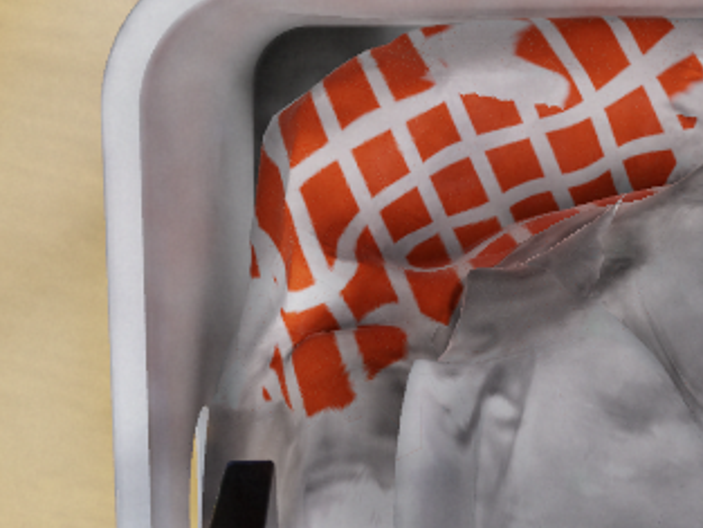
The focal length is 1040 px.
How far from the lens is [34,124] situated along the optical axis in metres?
0.324

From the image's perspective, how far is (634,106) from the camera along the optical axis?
22.0 cm

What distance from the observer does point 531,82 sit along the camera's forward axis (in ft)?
0.717

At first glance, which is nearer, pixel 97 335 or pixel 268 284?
pixel 268 284

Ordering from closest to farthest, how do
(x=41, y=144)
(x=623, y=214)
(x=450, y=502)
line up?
(x=450, y=502) → (x=623, y=214) → (x=41, y=144)

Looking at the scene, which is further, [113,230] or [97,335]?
[97,335]

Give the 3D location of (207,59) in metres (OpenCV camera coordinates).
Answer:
(-0.030, -0.043, 0.216)

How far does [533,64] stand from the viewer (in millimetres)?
222

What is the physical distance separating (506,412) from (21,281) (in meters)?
0.229

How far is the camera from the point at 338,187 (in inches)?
8.67

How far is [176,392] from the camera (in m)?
0.196

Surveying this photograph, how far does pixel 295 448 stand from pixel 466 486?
5.1 cm

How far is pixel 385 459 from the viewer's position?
0.186 m

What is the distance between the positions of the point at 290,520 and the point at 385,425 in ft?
0.078

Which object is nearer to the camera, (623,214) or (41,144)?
(623,214)

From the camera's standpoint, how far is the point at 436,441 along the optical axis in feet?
0.499

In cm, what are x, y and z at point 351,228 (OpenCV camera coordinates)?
(0.0, -0.8, 21.8)

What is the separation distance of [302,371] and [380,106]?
0.064 meters

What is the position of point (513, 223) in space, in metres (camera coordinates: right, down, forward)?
(0.035, -0.009, 0.227)

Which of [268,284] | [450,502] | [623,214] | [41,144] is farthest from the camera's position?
[41,144]

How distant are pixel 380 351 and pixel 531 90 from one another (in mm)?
65

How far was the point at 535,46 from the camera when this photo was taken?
227 millimetres

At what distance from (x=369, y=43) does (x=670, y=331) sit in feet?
0.609
